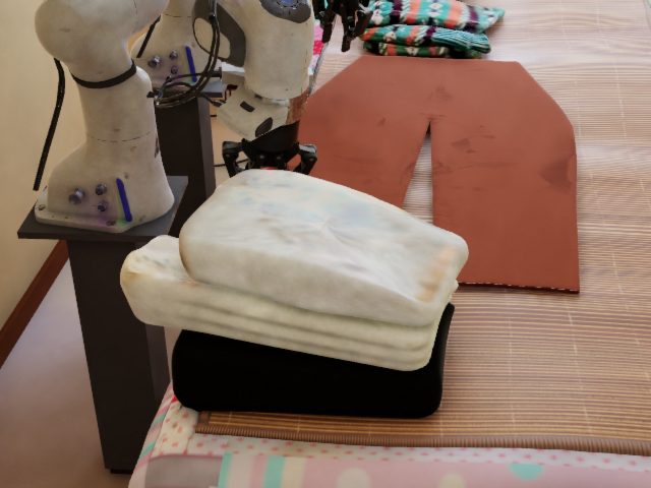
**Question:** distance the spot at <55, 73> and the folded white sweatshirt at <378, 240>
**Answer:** 1.46 metres

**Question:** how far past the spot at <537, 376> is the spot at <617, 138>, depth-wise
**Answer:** 0.63 metres

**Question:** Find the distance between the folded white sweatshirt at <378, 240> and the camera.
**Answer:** 1.28 metres

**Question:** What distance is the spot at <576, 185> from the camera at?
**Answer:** 1.74 metres

